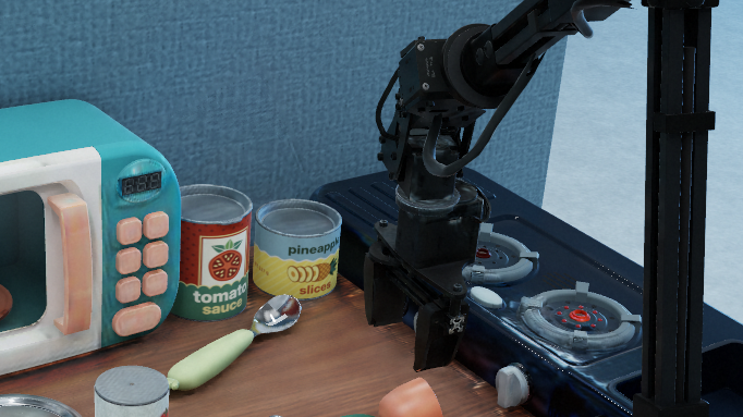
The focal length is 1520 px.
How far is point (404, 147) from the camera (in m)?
0.91
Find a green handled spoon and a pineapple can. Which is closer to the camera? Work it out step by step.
Green handled spoon: at (208, 365), depth ≈ 104.5 cm
Pineapple can: at (279, 256), depth ≈ 115.3 cm
Comparison: 104.5 < 115.3
Closer: green handled spoon
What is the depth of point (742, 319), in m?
2.72
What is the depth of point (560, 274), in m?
1.16
